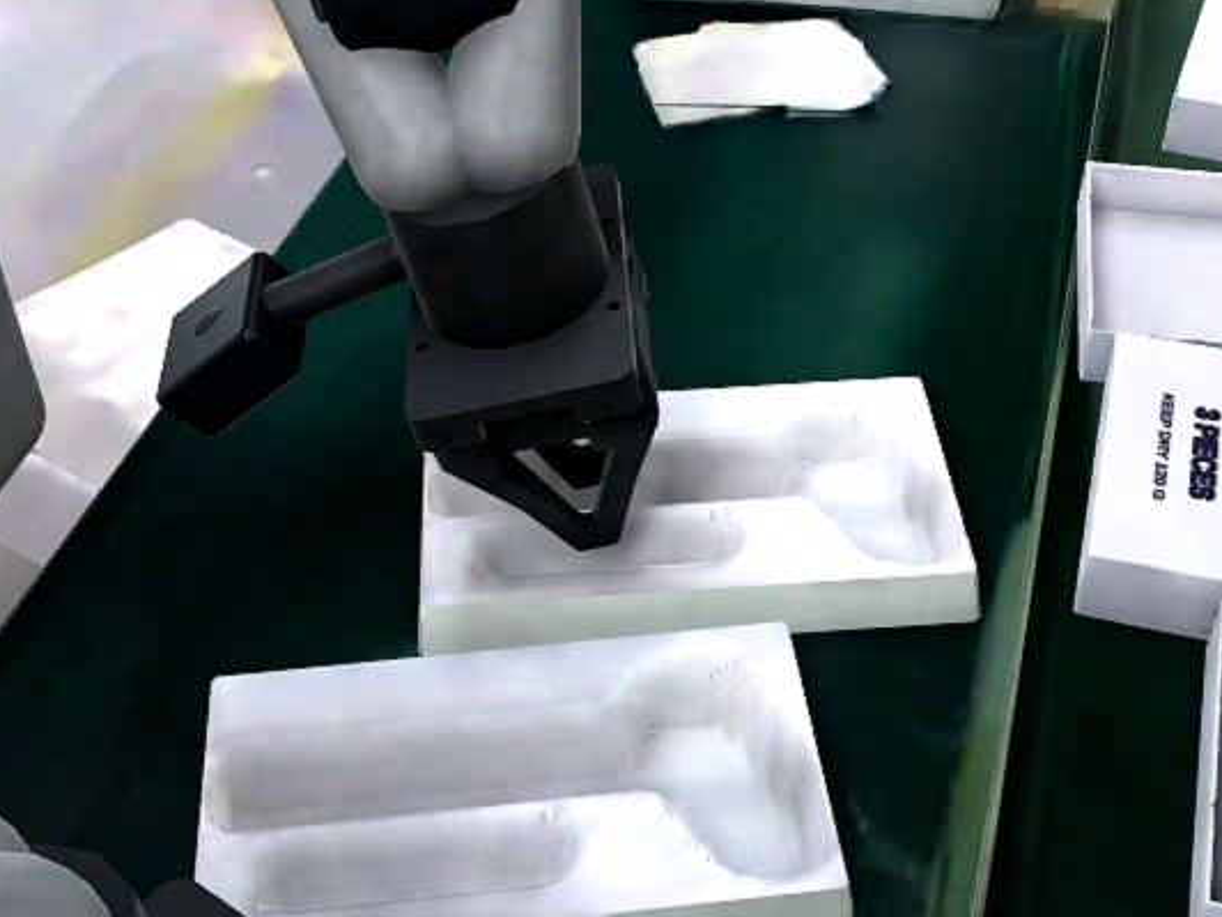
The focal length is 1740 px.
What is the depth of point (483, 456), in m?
0.507
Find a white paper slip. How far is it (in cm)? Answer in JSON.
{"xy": [736, 65], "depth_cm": 81.8}
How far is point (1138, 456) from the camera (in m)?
0.561
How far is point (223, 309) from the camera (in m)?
0.512
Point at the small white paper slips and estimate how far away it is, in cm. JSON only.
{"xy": [653, 51], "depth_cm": 83.3}
